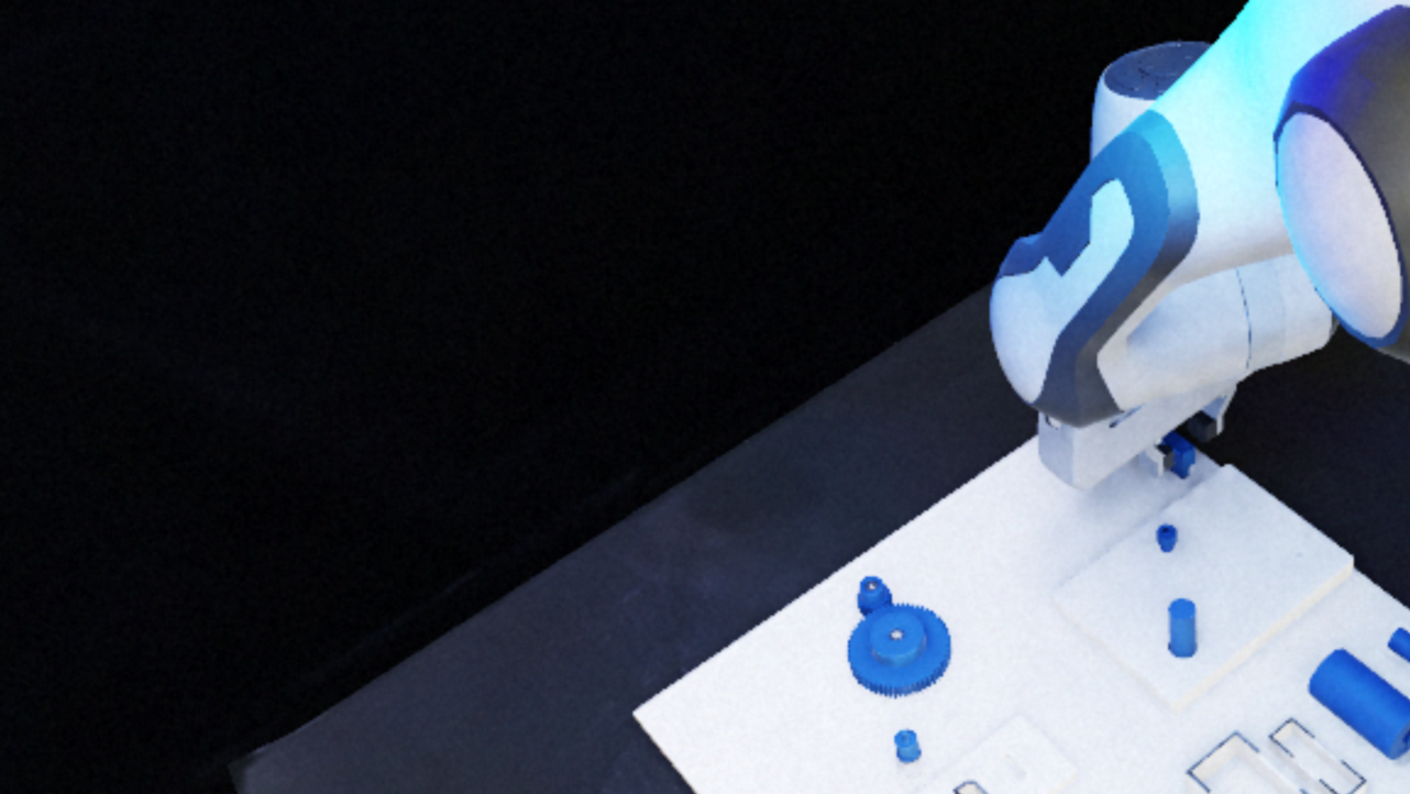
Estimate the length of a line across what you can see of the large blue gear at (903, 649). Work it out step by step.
Real size: about 6.2 cm
Endpoints: (853, 674), (946, 628)
Size in the image = sqrt((946 - 853)^2 + (674 - 628)^2) = 104 px
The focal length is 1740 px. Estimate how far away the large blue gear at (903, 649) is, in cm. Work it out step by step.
Depth = focal length * real size / size in the image = 1740 * 6.2 / 104 = 103.7 cm
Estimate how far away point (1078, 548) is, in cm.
108.5
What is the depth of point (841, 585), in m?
1.084
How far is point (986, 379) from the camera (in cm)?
120.9
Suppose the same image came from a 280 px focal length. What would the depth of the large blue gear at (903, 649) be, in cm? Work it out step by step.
Depth = focal length * real size / size in the image = 280 * 6.2 / 104 = 16.7 cm
